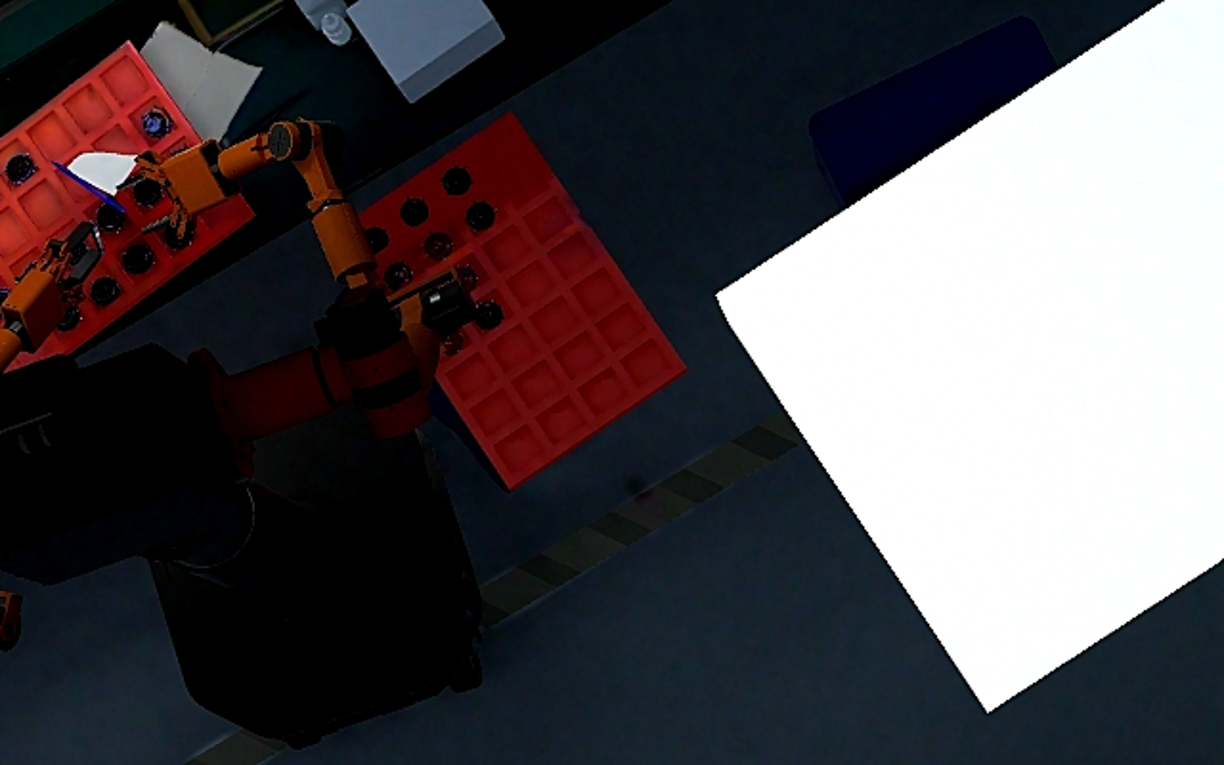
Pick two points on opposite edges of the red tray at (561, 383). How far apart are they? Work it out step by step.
Physical size: about 49.9 cm
Edges: (422, 170), (600, 431)
Size in the image = sqrt((600 - 422)^2 + (431 - 170)^2) = 316 px
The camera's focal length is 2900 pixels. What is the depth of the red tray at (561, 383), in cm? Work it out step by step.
Depth = focal length * physical size / size in the image = 2900 * 49.9 / 316 = 457.9 cm
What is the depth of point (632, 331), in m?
4.42
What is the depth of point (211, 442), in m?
3.38
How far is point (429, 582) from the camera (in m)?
4.51
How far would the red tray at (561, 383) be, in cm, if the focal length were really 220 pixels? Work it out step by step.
Depth = focal length * physical size / size in the image = 220 * 49.9 / 316 = 34.7 cm
